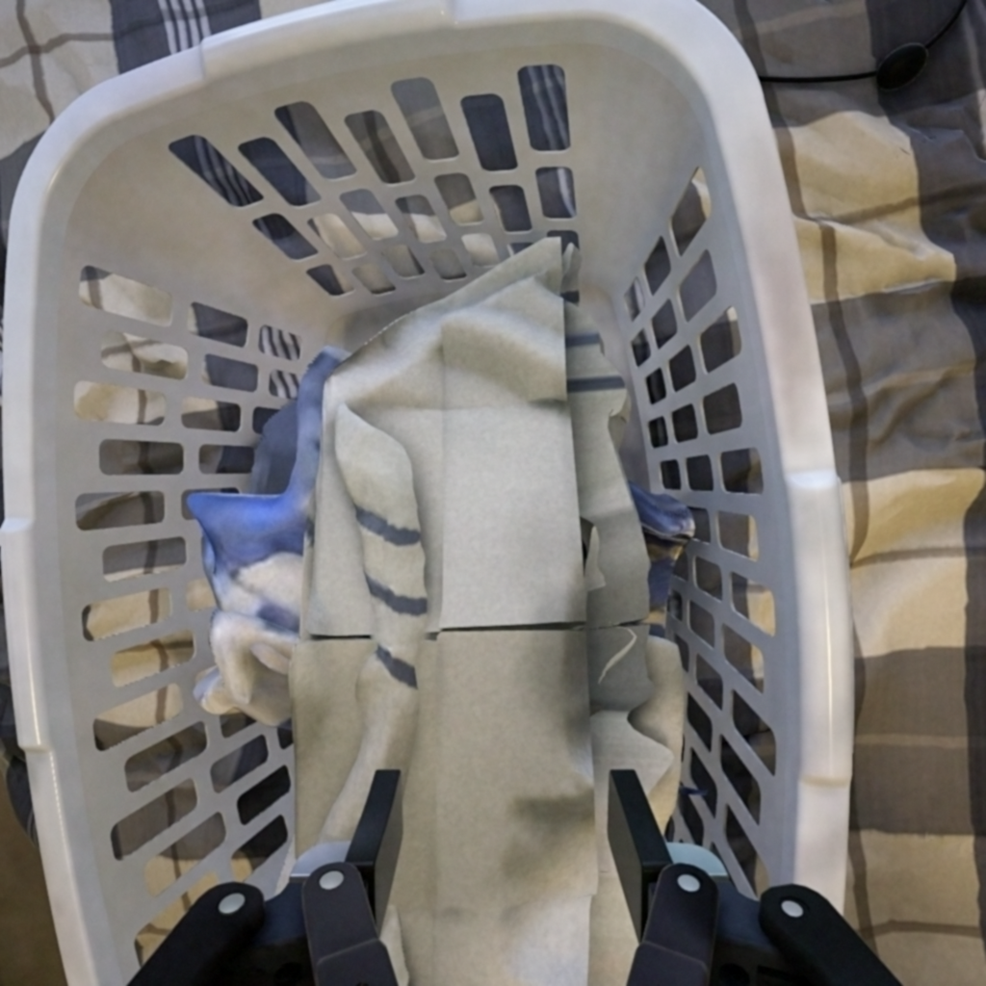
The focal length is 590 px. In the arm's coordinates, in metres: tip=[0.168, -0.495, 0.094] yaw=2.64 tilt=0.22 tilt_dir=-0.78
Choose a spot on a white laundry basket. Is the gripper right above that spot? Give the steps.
White laundry basket: pixel (670, 86)
Where the gripper would land: (540, 687)
Error right in the image ≈ 0.051 m
Error up in the image ≈ 0.260 m
Image right, in the arm's axes = (cos(yaw), sin(yaw)) = (cos(2.64), sin(2.64)) = (-0.877, 0.481)
Image up, in the arm's axes = (-sin(yaw), cos(yaw)) = (-0.481, -0.877)
Move = error right × image right + error up × image up = 0.051 × (-0.877, 0.481) + 0.260 × (-0.481, -0.877) = (-0.170, -0.203) m
Target = tip + move = (0.168, -0.495) + (-0.170, -0.203) = (-0.002, -0.698) m
Length of the move = √((-0.170)² + (-0.203)²) = 0.265 m
Lined up (within 0.02 m)? 0.265 ≥ 0.02, so no
